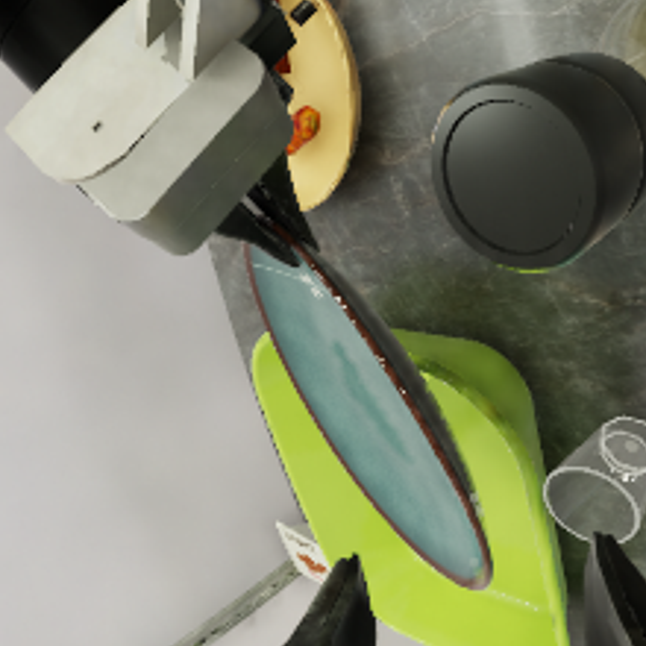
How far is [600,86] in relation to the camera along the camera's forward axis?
8.2cm

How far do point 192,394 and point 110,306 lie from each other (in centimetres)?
14.8

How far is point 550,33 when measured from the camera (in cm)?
30.7

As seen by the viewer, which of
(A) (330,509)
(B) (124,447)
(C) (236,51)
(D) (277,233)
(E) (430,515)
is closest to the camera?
(C) (236,51)

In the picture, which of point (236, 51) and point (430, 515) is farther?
point (430, 515)

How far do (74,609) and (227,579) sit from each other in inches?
8.40

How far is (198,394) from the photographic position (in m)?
0.766

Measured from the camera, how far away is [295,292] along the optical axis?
0.347 metres

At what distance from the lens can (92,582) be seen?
0.690 meters

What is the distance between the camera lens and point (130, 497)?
71.8 cm

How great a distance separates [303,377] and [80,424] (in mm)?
384

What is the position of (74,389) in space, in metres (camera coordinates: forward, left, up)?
(0.664, 0.271, -0.082)

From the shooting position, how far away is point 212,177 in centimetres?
12.2

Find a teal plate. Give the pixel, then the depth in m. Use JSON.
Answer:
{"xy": [371, 421], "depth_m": 0.360}

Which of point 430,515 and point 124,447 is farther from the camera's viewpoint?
point 124,447

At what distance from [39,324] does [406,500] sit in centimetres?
44.8

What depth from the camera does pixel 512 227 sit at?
0.300 ft

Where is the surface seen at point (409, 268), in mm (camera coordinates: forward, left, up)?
(475, -65, 41)
